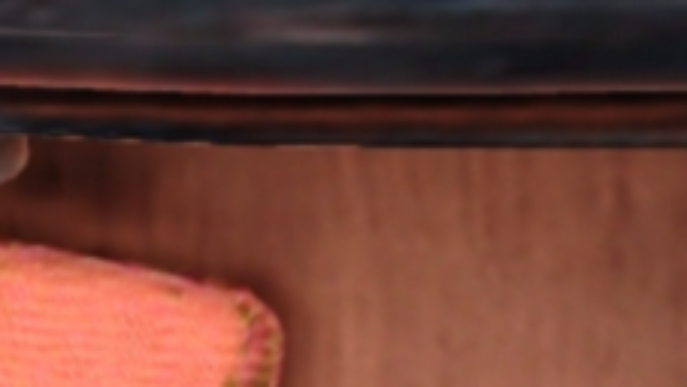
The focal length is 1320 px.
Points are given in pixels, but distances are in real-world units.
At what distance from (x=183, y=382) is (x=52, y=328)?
16mm

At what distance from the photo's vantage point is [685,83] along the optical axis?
9.3 cm

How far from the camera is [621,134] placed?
0.10 meters

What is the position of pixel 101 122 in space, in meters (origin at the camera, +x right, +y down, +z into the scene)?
(-0.020, -0.006, 0.108)

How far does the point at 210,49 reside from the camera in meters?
0.10

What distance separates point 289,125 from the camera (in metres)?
0.10

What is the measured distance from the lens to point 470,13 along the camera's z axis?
9.1 cm

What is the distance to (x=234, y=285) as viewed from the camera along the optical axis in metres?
0.14

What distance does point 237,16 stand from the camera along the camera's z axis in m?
0.10

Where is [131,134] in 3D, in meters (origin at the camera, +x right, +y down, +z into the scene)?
(-0.017, -0.005, 0.108)

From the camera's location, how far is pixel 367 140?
0.339 feet

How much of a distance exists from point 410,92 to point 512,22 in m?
0.01

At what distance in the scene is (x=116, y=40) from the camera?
3.85 inches

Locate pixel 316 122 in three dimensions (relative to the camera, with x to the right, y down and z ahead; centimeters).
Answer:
(-0.2, -0.6, 10.4)
